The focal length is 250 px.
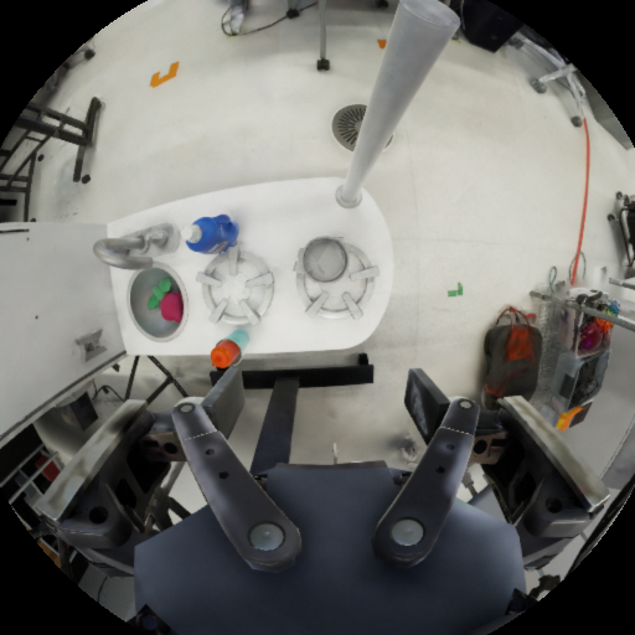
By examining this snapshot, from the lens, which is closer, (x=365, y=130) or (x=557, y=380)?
(x=365, y=130)

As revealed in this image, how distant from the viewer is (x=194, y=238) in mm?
282

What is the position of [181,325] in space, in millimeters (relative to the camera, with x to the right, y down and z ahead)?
(-262, 16, 430)

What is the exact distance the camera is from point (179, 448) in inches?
2.76

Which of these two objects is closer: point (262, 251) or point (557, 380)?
point (262, 251)

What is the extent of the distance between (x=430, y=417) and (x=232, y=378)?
8.7cm

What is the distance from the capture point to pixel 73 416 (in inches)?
34.51

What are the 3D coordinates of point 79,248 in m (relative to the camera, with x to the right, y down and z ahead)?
(-0.458, -0.133, 0.308)

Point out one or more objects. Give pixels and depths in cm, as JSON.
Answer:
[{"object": "gray sink bowl", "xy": [145, 278], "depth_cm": 43.5}, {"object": "teal container", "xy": [238, 335], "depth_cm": 40.0}, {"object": "orange bottle", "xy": [223, 357], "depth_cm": 34.6}, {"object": "blue bottle", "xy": [226, 235], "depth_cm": 34.4}, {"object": "pink toy", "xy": [169, 301], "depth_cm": 44.0}, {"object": "backpack", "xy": [516, 370], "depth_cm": 81.9}]

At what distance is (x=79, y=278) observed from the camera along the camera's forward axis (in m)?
0.315

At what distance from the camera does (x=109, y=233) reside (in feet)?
1.257

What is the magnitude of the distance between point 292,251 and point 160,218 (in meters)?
0.269

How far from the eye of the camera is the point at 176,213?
38.0cm

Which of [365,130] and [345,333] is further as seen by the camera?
[345,333]

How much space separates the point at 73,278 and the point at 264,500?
525 mm

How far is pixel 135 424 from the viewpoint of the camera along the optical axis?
0.201ft

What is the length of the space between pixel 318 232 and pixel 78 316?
47.8cm

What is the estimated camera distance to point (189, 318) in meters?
0.430
